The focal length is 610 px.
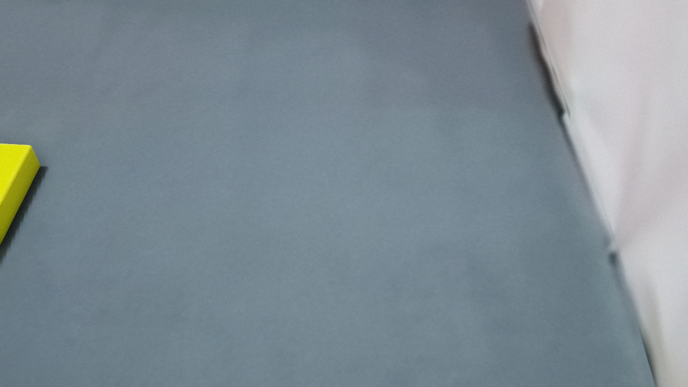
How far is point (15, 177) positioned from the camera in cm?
28.5

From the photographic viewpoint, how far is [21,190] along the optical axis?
29.2cm

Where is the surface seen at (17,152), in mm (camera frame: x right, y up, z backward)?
(-159, 20, -295)

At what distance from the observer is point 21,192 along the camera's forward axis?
0.292 metres

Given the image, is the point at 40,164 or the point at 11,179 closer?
the point at 11,179

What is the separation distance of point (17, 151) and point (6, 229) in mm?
40

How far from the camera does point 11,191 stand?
28.3 centimetres

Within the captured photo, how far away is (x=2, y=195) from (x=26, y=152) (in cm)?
2.8

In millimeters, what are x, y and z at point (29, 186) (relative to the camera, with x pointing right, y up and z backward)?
(-155, 3, -299)

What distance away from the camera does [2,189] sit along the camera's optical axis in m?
0.279

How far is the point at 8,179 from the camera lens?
28.3 cm

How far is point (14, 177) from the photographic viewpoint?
11.22 inches

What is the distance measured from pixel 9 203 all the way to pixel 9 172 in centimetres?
1.6

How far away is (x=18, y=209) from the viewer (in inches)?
11.39

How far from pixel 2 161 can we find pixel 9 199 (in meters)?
0.022

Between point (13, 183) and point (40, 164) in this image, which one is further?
point (40, 164)

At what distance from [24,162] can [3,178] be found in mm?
14

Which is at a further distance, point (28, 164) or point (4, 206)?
point (28, 164)

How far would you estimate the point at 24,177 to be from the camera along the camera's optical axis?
294 millimetres

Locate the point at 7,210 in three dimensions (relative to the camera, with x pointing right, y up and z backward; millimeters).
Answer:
(-155, -8, -280)

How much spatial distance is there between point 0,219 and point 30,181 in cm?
3.0
